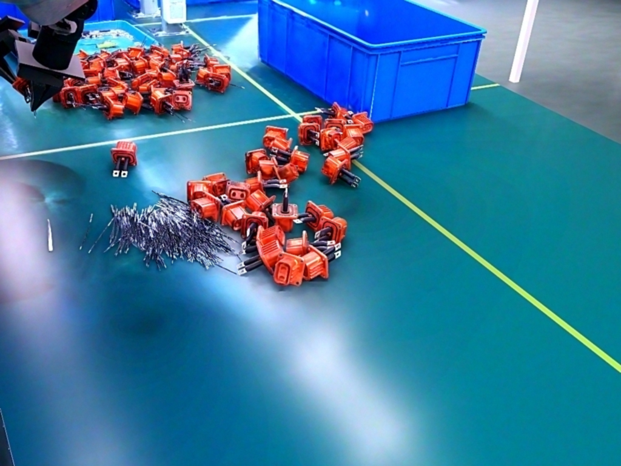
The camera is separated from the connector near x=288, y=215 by 999 mm.
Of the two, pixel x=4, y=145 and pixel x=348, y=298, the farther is pixel x=4, y=145.
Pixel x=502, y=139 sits 1369 mm from the camera.
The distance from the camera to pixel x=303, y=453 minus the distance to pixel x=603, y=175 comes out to -587 mm.
